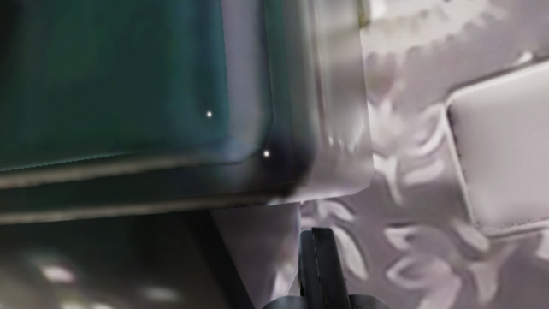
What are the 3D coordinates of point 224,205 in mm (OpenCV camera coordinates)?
(-12, 12, 94)

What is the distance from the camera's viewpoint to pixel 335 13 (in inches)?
5.34

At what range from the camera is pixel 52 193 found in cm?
10.2

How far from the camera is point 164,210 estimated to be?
9.9cm

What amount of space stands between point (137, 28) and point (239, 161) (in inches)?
1.26

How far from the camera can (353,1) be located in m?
0.201

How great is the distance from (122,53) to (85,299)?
0.101 meters

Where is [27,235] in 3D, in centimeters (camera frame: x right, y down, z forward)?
(-7.7, 2.5, 12.2)

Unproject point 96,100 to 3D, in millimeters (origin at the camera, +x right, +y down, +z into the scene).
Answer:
(-34, -10, 74)

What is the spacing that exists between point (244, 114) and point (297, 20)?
0.031 m

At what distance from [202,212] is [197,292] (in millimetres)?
32

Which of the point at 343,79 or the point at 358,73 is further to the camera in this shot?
the point at 358,73

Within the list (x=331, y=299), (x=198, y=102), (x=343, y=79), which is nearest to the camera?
(x=198, y=102)

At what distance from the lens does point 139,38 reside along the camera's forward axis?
0.072m

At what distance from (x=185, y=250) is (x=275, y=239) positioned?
4.9 cm

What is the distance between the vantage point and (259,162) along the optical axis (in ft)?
0.269

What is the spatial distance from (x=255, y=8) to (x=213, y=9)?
0.040 feet

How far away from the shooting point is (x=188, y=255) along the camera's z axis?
10.9cm

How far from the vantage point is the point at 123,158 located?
7.6 centimetres

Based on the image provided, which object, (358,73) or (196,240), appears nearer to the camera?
(196,240)

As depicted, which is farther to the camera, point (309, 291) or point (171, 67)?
point (309, 291)

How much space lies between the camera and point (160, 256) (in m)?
0.112

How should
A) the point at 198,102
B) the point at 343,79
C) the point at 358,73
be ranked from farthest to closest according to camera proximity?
1. the point at 358,73
2. the point at 343,79
3. the point at 198,102
